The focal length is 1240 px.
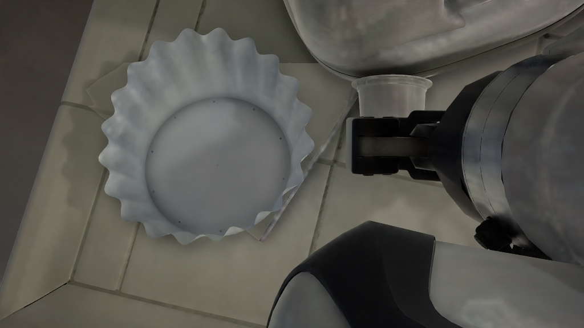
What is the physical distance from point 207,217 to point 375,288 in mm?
403

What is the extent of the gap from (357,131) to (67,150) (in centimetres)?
26.5

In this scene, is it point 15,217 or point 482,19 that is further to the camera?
point 15,217

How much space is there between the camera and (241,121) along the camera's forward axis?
788mm

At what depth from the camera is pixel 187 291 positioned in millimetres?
757

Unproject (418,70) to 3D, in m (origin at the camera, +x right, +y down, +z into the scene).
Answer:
(0.078, -0.058, 0.764)

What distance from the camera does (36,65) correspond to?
183.7 centimetres

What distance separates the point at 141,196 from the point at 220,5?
14.2 centimetres

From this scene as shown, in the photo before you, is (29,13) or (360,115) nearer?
(360,115)

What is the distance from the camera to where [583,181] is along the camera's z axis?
0.407 m

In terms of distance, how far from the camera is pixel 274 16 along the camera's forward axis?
0.810m

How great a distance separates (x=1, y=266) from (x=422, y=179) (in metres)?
1.219

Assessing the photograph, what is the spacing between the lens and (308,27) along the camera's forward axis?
28.84 inches

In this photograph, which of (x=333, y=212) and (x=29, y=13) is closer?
(x=333, y=212)

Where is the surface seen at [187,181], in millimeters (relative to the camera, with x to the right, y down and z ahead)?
(-66, 11, 778)

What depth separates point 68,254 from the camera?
772 millimetres

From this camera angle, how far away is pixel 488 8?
0.745 m
